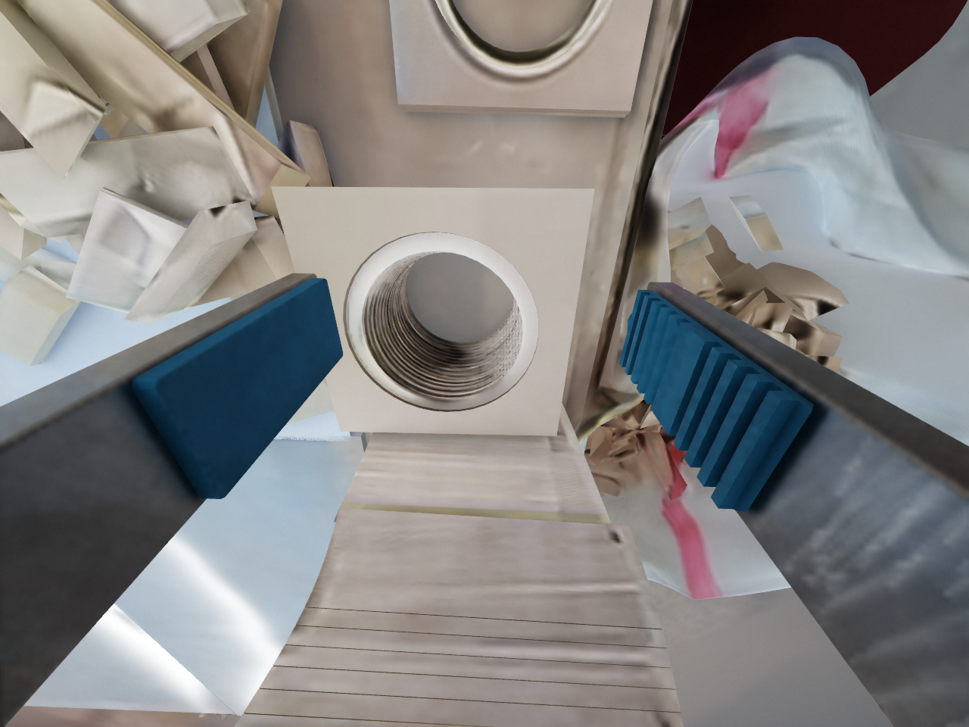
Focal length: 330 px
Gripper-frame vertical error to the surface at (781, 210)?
Up by 1.1 cm
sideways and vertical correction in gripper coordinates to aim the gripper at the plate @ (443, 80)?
Left by 2.3 cm, up by 7.6 cm
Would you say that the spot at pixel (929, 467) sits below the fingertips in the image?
Yes
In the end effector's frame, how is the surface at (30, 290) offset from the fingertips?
Left by 29.6 cm, down by 3.1 cm, forward by 12.4 cm
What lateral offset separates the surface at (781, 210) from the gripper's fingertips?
Right by 21.8 cm
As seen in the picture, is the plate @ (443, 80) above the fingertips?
Yes
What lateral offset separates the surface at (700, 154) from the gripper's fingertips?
Right by 13.5 cm
